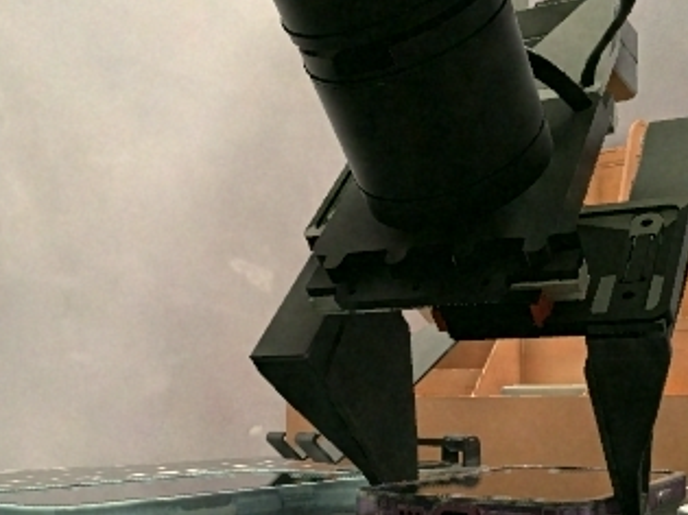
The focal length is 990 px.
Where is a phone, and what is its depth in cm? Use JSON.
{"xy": [451, 507], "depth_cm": 27.8}
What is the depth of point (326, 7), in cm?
23.3
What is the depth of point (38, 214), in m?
0.721
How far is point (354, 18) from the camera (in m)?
0.232
